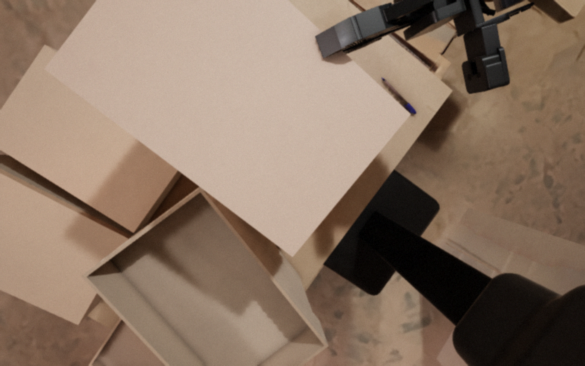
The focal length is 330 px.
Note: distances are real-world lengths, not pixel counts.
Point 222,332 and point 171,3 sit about 0.558 meters from each other.
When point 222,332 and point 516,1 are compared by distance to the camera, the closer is point 516,1.
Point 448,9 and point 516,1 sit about 0.104 meters from each other.
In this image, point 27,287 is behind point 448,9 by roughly 0.357 meters.
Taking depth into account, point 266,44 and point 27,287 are 0.759 meters apart.
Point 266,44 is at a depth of 0.381 meters.
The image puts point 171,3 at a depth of 0.364 meters.
